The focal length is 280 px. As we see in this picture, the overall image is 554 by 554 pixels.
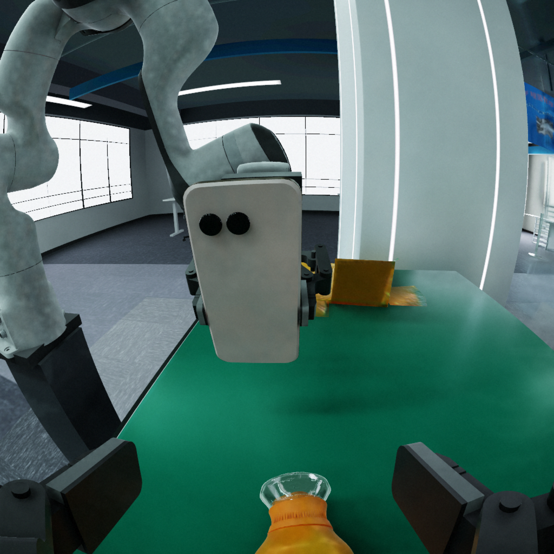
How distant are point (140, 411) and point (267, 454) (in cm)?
18.6

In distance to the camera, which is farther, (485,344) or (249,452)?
(485,344)

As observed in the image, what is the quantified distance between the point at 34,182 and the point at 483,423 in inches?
32.39

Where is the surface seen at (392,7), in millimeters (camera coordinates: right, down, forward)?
(398, -929, 567)

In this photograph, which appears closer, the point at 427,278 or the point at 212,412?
the point at 212,412

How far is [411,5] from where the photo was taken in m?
0.55

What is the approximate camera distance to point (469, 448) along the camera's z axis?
23.7cm

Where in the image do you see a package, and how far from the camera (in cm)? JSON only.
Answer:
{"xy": [365, 290], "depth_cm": 60.7}

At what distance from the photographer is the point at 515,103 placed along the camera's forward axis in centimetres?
60.8

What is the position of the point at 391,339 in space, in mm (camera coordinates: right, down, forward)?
(219, 119, 489)

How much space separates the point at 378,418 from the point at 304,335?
232 mm

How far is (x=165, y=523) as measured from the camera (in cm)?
17.6

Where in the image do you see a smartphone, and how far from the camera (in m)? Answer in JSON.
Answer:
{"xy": [250, 307], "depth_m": 0.207}

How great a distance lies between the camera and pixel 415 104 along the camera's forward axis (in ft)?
2.29

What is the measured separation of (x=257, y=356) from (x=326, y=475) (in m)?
0.16

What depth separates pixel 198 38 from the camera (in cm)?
25.8

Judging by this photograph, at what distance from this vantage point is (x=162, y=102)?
313mm

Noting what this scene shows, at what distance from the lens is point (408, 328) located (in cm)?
52.2

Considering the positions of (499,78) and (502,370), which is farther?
(499,78)
